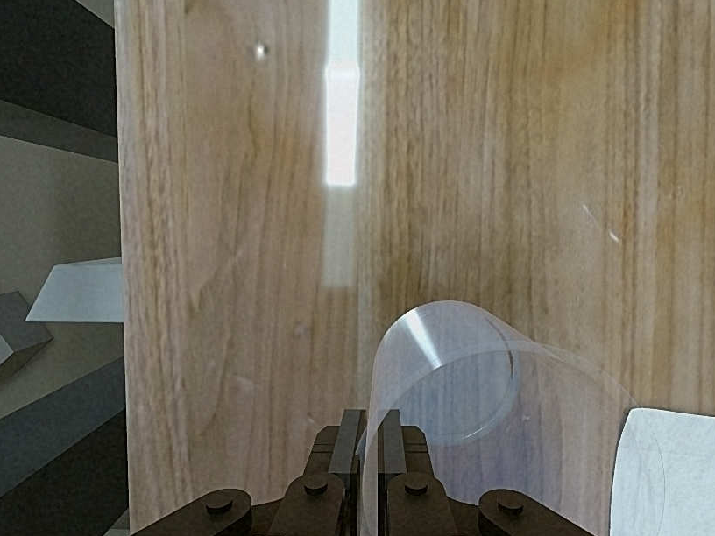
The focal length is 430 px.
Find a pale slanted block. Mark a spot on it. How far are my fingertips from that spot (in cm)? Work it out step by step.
Where the fingertips would meet: pixel (371, 451), depth ≈ 12.8 cm
Pale slanted block: pixel (86, 287), depth ≈ 75.9 cm
Forward = object depth − fingertip depth = 75.9 − 12.8 = 63.1 cm
Right of the fingertips ≈ -52.1 cm
Down from the fingertips ≈ -0.4 cm
Distance = √(forward² + right² + down²) = √(63.1² + (-52.1)² + (-0.4)²) = 81.8 cm
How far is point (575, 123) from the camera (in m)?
0.192
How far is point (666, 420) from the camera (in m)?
0.195
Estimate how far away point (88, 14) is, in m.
0.507
